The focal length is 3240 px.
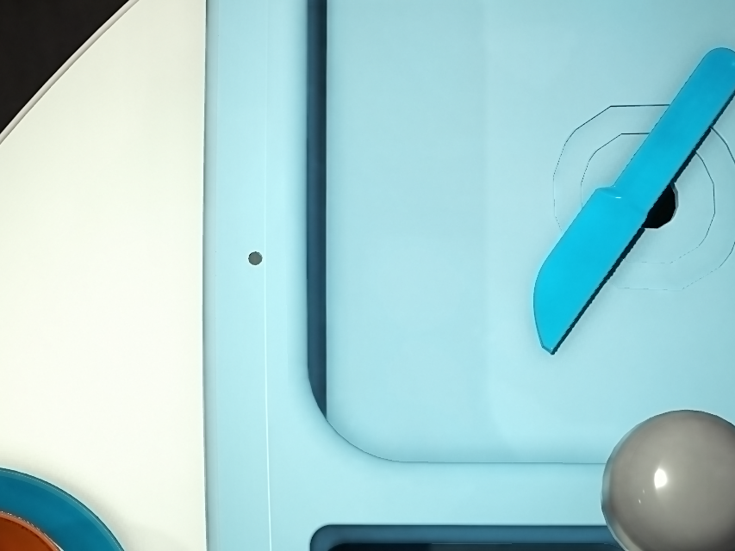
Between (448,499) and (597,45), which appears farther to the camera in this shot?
(597,45)

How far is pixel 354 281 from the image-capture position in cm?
91.2

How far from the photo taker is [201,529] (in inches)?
36.83

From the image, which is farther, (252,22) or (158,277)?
(158,277)

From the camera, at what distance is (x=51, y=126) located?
956 millimetres

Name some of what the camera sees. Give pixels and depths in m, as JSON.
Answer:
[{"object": "toy knife", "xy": [561, 302], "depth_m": 0.915}]

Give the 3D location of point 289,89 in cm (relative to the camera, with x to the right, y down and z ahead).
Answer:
(-2.1, -5.0, 86.1)

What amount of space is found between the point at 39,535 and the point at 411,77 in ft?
0.554

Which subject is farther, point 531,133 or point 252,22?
point 531,133

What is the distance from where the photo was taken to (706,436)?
651 mm

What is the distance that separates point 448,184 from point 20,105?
1148 millimetres

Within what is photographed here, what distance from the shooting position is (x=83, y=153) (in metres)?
0.955

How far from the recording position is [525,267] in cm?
91.9

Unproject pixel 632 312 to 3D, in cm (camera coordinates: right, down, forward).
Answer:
(7.5, 1.0, 92.0)

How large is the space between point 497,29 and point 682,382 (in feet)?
0.376

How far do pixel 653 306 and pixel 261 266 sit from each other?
13.0 cm

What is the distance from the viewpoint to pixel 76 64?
0.961 metres

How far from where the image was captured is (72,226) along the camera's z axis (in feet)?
3.119
